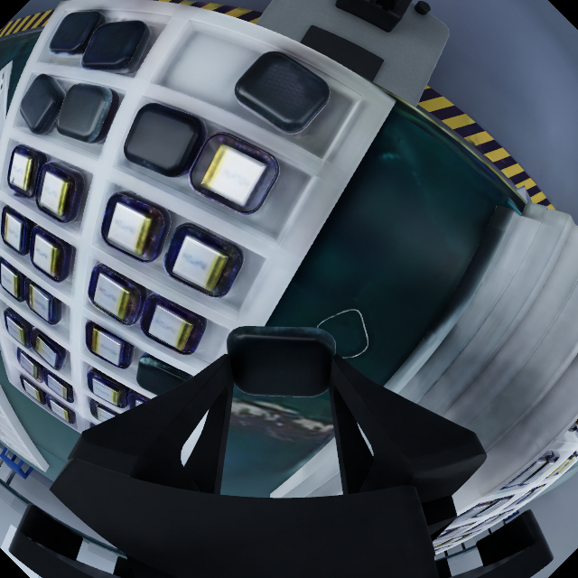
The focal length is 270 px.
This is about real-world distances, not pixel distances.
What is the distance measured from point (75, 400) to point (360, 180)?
1.136 ft

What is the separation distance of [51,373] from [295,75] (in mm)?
345

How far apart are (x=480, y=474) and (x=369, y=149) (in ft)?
0.711

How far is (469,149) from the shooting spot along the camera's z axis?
0.478 feet

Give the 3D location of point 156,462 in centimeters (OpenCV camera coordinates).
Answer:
(-2.8, 3.6, 4.3)

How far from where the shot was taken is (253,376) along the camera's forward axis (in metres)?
0.111

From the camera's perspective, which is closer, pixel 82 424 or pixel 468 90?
pixel 82 424

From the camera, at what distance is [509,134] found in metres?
0.662

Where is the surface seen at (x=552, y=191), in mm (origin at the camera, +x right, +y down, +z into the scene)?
(1203, -444, 736)

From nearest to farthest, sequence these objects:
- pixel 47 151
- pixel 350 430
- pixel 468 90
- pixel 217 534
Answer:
pixel 217 534
pixel 350 430
pixel 47 151
pixel 468 90

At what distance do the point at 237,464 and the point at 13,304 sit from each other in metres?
0.314

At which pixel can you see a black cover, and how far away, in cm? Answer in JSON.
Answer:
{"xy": [258, 366], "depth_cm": 10.9}

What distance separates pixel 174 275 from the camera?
16.0cm

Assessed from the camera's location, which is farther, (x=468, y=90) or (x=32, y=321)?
(x=468, y=90)

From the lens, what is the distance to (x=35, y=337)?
0.181 meters

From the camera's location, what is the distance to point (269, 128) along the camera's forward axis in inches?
5.28

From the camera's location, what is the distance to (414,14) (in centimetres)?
38.6

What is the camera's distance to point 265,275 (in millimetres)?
158
